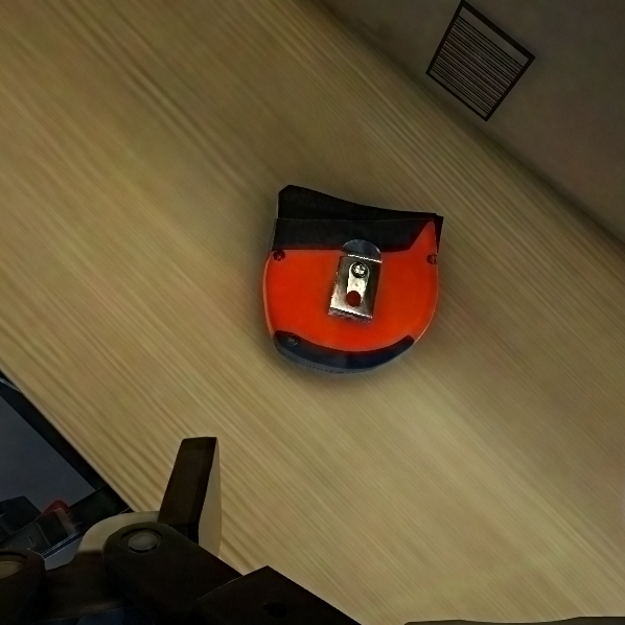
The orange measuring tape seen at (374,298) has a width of 7.8 centimetres.
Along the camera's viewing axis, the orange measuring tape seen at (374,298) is 32.7 centimetres out.
